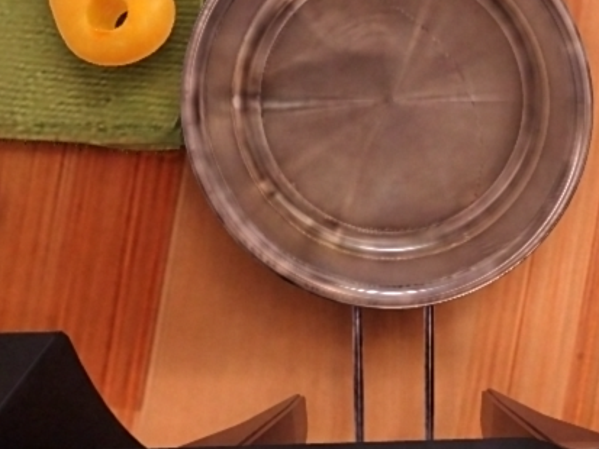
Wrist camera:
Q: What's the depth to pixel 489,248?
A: Somewhere near 14.6 cm.
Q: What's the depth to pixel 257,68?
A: Somewhere near 16.5 cm.
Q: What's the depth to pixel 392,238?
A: Somewhere near 17.0 cm.
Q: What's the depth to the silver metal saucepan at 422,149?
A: Somewhere near 16.4 cm.
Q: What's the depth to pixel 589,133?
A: Somewhere near 12.8 cm.
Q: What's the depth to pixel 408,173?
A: Somewhere near 16.6 cm.
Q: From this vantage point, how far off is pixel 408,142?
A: Its depth is about 16.4 cm.
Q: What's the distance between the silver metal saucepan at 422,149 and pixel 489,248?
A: Close to 3.5 cm.
